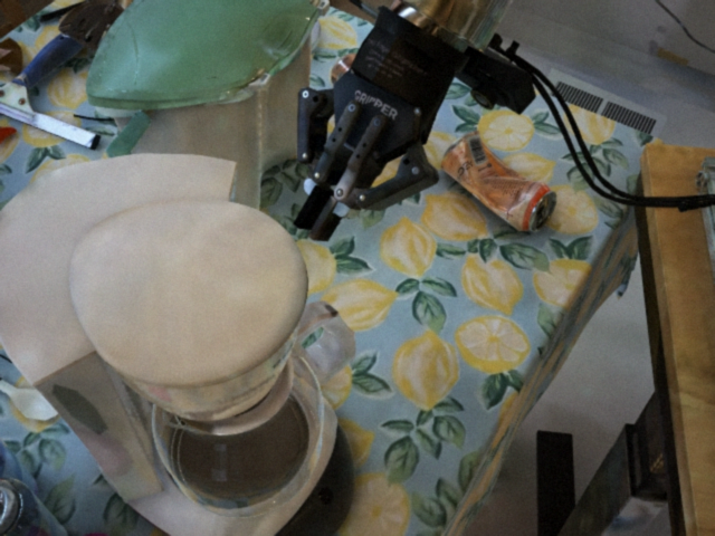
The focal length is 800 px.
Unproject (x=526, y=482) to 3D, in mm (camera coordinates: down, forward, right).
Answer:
(421, 1569, 331)

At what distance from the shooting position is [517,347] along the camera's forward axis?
875 millimetres

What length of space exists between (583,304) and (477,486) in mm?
289

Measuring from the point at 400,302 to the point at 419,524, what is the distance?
0.834 ft

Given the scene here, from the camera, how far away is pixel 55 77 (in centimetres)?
112.9

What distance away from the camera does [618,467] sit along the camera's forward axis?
101.3cm

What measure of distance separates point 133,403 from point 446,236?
0.441 m

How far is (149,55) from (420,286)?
15.19 inches

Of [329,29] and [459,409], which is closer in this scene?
[459,409]

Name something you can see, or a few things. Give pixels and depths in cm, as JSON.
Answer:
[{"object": "orange can", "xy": [512, 192], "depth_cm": 94.5}]

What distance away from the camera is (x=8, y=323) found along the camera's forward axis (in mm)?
531

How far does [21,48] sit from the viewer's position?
116.6 cm

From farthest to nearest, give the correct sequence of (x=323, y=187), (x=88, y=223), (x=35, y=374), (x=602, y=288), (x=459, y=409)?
(x=602, y=288) > (x=459, y=409) > (x=323, y=187) > (x=88, y=223) > (x=35, y=374)

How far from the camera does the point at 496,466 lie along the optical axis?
0.964 m

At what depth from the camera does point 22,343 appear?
522 mm

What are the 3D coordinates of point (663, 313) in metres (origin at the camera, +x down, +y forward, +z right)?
(0.048, 0.846, 0.322)

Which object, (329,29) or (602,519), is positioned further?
(329,29)

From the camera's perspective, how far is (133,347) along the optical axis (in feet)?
1.678
